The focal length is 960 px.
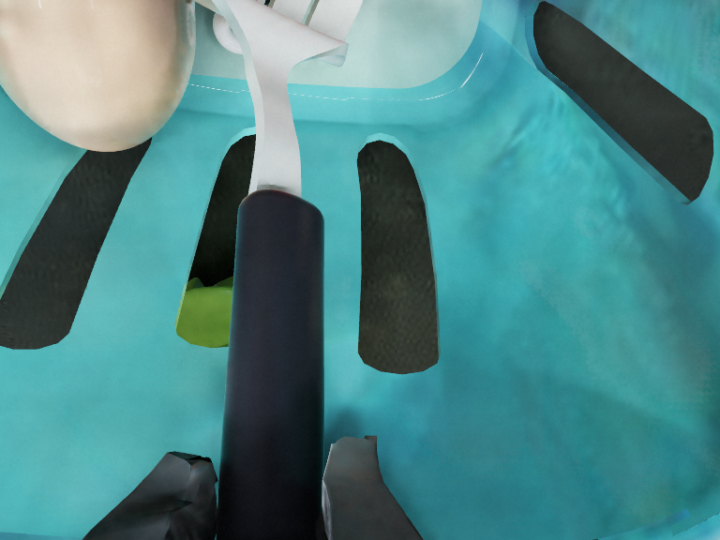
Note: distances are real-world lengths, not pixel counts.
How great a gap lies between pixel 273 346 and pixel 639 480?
0.058m

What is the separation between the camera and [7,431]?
147 millimetres

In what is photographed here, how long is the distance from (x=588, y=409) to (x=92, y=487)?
76 mm

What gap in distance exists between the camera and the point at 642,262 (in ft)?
0.522

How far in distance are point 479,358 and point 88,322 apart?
2.68 inches

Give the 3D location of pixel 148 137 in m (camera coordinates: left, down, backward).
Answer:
(0.044, -0.028, -0.202)

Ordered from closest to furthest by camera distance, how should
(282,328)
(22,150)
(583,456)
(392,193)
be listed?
(282,328) → (583,456) → (22,150) → (392,193)

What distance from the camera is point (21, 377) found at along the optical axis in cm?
15.6

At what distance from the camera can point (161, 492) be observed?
10.4 cm

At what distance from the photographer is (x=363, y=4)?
0.217 m

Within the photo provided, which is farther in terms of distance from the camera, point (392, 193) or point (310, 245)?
point (392, 193)

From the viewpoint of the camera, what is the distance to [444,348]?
16.7cm

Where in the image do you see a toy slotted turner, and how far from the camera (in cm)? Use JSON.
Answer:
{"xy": [279, 257], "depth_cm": 12.8}

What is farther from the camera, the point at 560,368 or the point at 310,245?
the point at 560,368

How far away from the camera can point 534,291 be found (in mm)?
175

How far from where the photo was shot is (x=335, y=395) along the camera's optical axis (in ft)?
0.519

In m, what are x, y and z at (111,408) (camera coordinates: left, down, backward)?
(0.039, 0.022, -0.153)

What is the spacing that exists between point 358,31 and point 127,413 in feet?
0.358
